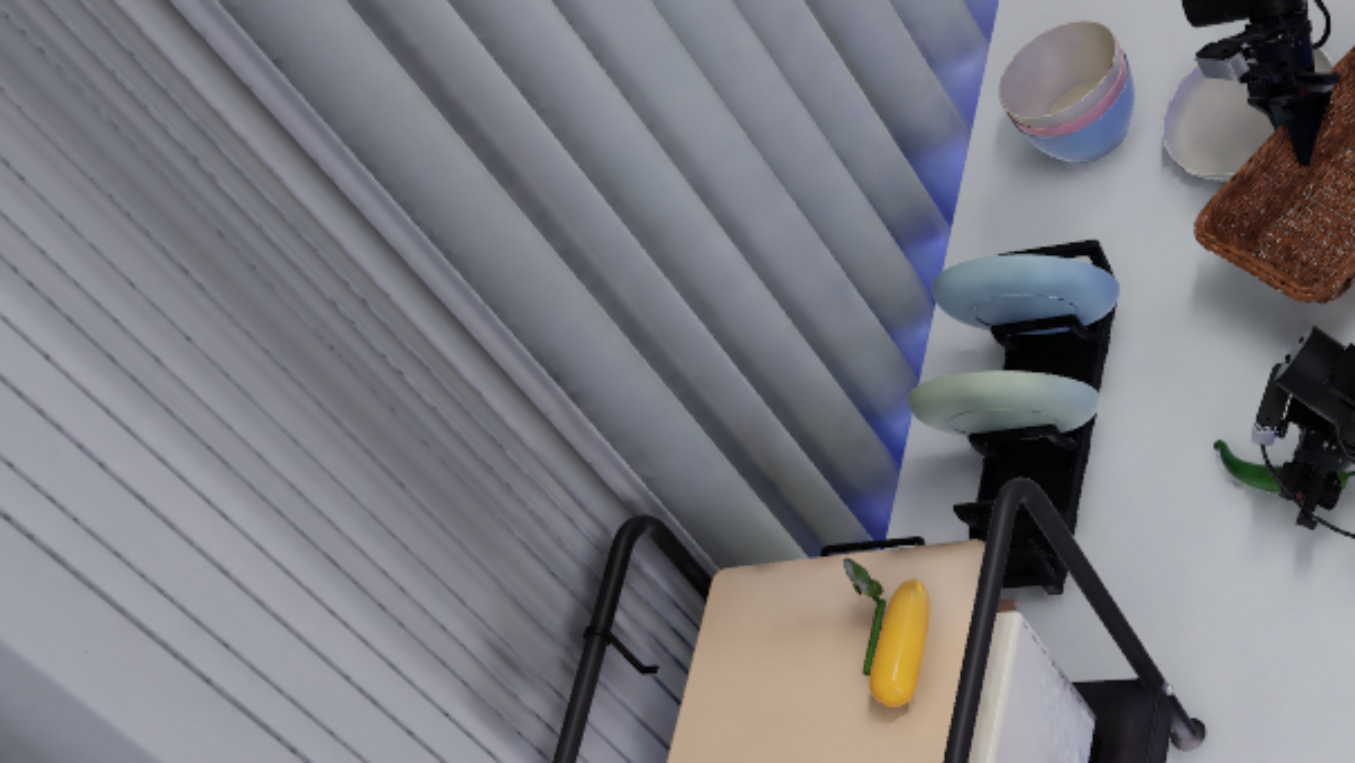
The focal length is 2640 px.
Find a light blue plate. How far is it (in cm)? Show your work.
Location: (963, 301)
Opposite edges: (933, 294), (1118, 286)
Apparent size = sqrt((1118 - 933)^2 + (294 - 286)^2) = 185 px
Real size: about 19.0 cm
Depth = focal length * real size / apparent size = 2640 * 19.0 / 185 = 271.1 cm
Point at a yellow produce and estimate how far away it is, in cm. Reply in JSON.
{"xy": [909, 638], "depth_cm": 221.8}
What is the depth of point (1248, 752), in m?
2.450
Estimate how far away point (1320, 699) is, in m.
2.442
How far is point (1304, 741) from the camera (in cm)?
242.7
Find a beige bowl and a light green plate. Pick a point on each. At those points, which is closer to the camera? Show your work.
Beige bowl: pixel (1044, 99), depth: about 295.1 cm
Light green plate: pixel (1066, 407), depth: about 261.7 cm
Comparison: 261.7 < 295.1
Closer to the camera: light green plate
